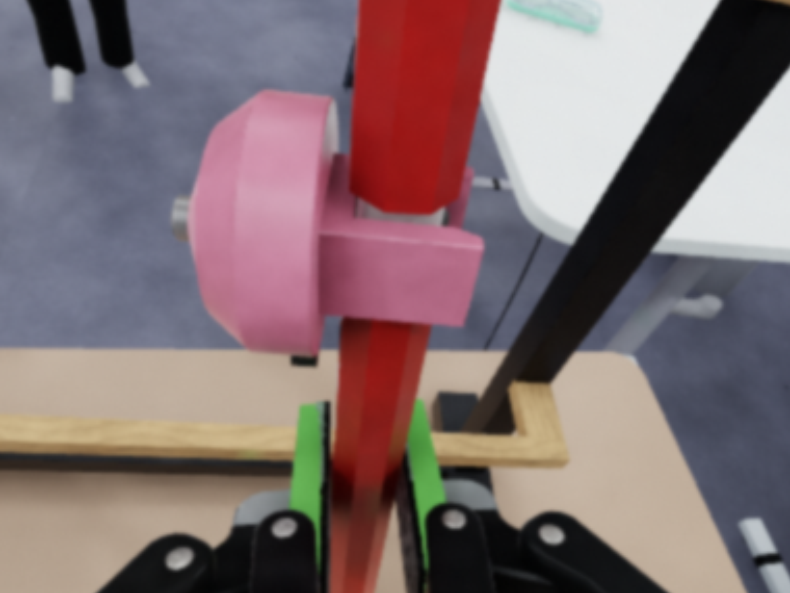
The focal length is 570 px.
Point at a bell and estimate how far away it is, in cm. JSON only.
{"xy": [298, 263], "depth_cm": 7.2}
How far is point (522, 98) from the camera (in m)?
0.744
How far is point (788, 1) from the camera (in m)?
0.150
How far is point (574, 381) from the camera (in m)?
0.482
